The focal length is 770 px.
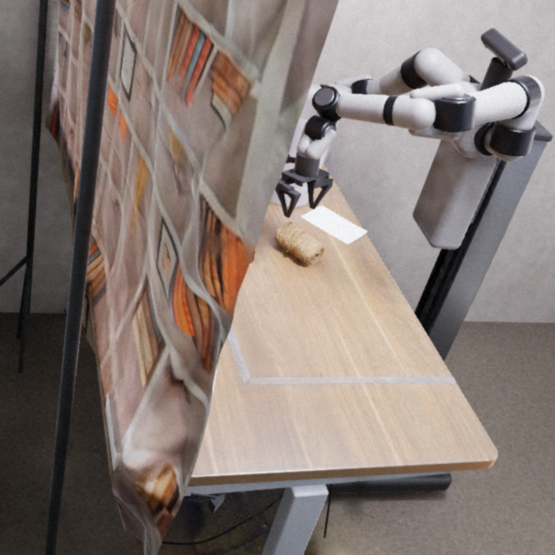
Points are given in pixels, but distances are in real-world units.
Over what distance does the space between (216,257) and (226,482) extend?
54.2 centimetres

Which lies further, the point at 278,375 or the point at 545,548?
the point at 545,548

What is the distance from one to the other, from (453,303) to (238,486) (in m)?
1.134

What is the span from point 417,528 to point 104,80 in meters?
1.916

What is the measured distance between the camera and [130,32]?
4.336ft

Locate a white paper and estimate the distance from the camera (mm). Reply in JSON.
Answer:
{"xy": [319, 216], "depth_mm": 2061}

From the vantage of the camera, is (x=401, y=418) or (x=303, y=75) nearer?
(x=303, y=75)

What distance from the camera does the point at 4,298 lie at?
272.8cm

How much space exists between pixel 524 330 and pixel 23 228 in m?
2.172

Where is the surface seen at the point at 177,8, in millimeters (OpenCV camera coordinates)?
(-138, -370, 1056)

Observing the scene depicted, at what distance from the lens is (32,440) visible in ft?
7.651

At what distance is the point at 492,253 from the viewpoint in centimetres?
216.1

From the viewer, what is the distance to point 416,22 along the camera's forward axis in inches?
98.45

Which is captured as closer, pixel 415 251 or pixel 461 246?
pixel 461 246

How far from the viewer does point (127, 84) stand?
4.444 ft

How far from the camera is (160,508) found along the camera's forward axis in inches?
45.56

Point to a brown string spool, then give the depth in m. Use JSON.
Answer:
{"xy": [291, 235], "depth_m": 1.850}

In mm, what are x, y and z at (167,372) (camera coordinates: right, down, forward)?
(-165, 142, 1153)

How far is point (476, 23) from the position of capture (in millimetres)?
2558
